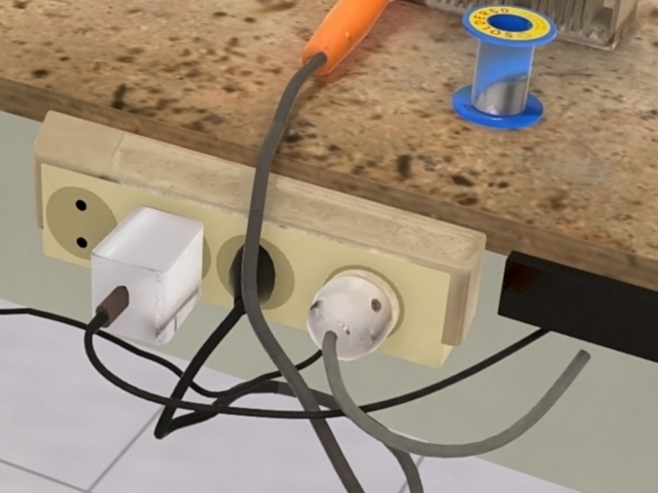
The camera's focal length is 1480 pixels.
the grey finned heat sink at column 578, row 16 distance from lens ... 75.5 centimeters
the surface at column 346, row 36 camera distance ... 69.2 centimeters
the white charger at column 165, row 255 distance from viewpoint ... 59.1 centimeters
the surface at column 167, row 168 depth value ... 63.1 centimeters
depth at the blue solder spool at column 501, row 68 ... 65.7 centimeters
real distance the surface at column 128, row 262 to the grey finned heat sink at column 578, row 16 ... 29.5 centimeters
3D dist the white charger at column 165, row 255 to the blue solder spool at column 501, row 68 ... 17.7 centimeters
